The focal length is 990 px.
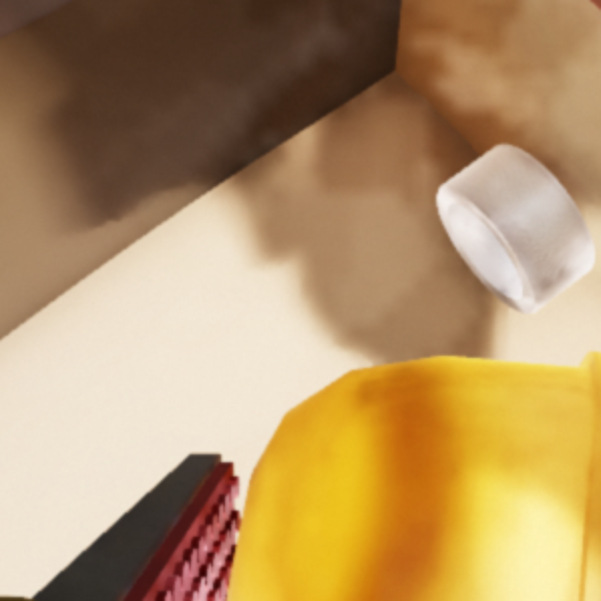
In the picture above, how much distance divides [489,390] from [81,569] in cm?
5.6

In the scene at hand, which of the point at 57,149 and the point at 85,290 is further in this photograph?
the point at 85,290

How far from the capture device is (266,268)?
26.7cm

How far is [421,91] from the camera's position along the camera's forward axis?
28.0 centimetres

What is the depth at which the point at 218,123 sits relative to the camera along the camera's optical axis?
0.816 ft

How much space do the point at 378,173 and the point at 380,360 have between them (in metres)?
0.054

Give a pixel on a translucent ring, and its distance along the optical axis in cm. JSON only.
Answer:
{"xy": [529, 262], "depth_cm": 22.8}

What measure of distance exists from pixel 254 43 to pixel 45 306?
8.9 cm

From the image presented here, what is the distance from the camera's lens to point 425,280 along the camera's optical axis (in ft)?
0.869

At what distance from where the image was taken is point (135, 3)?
0.194 metres

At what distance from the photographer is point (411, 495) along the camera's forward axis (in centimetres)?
12.9

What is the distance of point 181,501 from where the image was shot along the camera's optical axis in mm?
128

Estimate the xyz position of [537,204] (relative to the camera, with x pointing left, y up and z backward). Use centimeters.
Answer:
(-5.6, 2.3, -22.8)

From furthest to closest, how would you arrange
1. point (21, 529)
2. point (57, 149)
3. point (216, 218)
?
point (216, 218)
point (21, 529)
point (57, 149)

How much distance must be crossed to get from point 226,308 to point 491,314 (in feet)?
0.230

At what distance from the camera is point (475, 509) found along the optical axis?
0.418ft

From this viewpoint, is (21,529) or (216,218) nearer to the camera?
(21,529)

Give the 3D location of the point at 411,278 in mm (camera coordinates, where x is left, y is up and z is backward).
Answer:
(-30, 6, -265)
